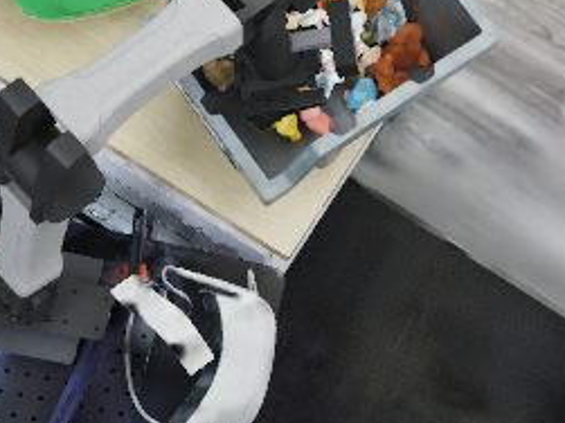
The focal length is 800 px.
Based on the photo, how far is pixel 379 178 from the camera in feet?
6.610

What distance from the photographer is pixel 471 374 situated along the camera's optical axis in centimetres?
191.4

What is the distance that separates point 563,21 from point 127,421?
64.34 inches

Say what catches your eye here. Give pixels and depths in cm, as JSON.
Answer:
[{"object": "white headgear", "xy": [230, 318], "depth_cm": 107.5}]

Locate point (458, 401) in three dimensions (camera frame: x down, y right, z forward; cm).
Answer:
(45.3, 42.1, 189.9)

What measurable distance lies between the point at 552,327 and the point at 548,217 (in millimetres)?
283

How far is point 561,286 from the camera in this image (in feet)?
6.462

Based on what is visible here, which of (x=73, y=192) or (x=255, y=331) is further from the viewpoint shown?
(x=255, y=331)

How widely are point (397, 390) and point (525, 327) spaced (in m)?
0.357

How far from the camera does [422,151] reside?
2036mm

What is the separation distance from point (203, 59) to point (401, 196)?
50.64 inches

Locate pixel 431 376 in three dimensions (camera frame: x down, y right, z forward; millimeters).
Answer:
(394, 358, 1909)

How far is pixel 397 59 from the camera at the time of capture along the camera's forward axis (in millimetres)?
1094

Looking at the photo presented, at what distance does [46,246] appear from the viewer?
35.96 inches

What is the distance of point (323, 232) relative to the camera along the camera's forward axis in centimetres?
197.8

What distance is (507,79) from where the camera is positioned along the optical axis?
2.092m

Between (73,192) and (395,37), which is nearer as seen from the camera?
(73,192)
